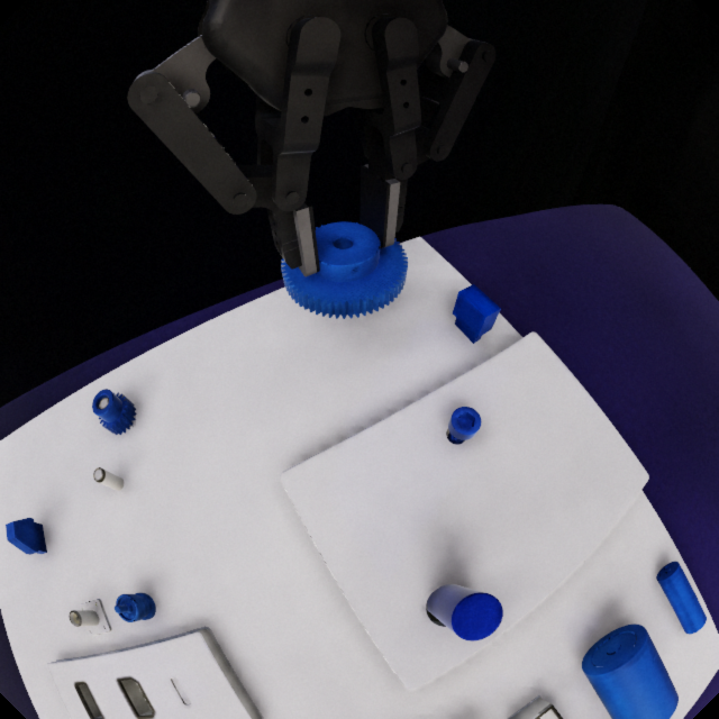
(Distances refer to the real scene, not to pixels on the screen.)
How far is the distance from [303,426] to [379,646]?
10.4cm

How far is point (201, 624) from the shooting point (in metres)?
0.105

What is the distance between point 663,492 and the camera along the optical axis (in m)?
0.132

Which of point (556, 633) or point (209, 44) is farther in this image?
point (556, 633)

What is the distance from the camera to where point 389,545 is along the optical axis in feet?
0.380

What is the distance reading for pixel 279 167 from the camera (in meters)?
0.097

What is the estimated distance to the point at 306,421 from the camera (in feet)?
0.524

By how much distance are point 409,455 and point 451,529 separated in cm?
3.6

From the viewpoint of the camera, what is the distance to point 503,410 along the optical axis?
0.146m

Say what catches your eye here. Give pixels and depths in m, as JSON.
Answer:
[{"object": "medium blue peg", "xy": [461, 609], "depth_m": 0.074}, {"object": "small blue cylinder", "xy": [673, 571], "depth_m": 0.092}, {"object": "blue flanged cylinder", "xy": [144, 609], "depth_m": 0.098}, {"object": "small blue block", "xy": [26, 531], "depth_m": 0.102}, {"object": "blue rectangular block", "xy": [475, 309], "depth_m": 0.164}, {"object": "large blue cylinder", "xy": [617, 639], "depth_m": 0.081}]

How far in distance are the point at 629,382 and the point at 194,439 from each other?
0.264m

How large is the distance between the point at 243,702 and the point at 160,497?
10.4 centimetres

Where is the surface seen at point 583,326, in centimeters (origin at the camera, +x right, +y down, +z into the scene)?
(15.6, -2.3, 19.9)

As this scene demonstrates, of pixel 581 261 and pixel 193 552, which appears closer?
pixel 193 552

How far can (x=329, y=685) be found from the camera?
0.092 metres

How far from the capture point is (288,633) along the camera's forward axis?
0.106m

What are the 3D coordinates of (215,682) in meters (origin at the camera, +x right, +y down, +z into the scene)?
(-0.059, 0.132, 0.084)
